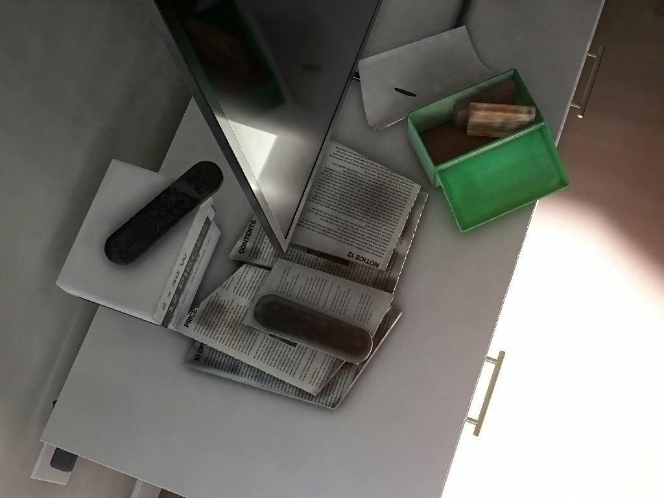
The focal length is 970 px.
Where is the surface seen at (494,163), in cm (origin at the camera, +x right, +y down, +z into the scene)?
(18.8, -10.0, 112.0)

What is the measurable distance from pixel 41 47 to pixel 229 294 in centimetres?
35.2

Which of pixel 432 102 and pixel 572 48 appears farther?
pixel 572 48

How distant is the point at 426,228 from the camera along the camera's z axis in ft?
3.763

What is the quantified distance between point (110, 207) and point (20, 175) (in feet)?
0.378

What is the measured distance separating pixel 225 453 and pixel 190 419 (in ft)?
0.186

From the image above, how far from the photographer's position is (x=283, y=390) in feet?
3.579

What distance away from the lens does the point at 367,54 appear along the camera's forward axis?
1.224m

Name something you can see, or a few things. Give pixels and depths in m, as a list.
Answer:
- green box [482,184]: 1.119 m
- remote control [127,251]: 1.001 m

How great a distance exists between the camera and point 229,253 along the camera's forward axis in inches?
45.66

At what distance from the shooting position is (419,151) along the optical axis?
114.7 centimetres

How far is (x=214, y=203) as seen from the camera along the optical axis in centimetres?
118.1

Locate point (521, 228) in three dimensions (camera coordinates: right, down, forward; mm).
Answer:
(223, -24, 1136)

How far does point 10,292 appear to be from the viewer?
991 mm

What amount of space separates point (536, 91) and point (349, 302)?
35.7 centimetres

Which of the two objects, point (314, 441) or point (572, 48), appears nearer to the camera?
point (314, 441)

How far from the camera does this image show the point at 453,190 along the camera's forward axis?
111.7 cm

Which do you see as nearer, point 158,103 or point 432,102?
point 432,102
